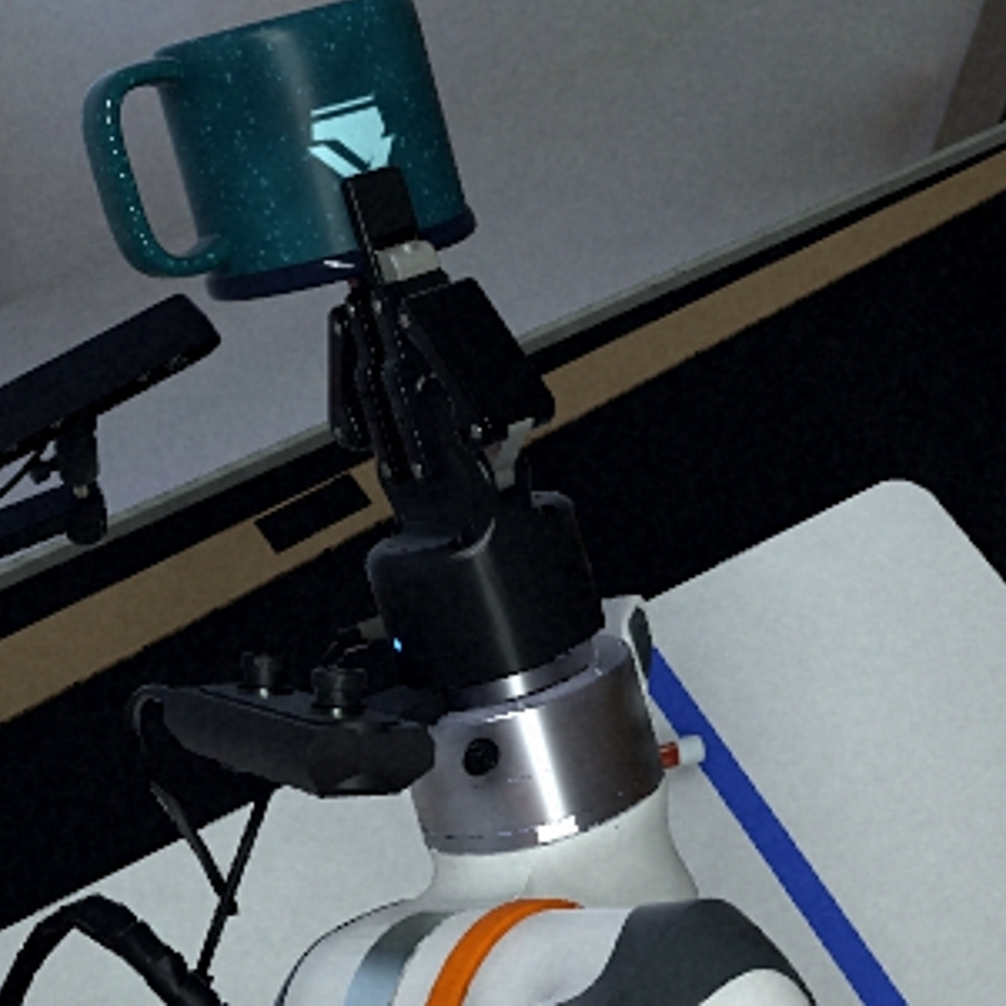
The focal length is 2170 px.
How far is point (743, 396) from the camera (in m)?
2.44
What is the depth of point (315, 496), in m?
2.29
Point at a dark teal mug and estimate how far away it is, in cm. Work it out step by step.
Location: (369, 91)
Endpoints: (100, 201), (443, 115)
Apparent size = √((443 − 100)² + (201 − 115)²) = 354 px
Actual size ≈ 12.3 cm
Distance from the camera = focal length × actual size ÷ apparent size = 2170 × 12.3 ÷ 354 = 75.4 cm
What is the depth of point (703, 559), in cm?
229.7
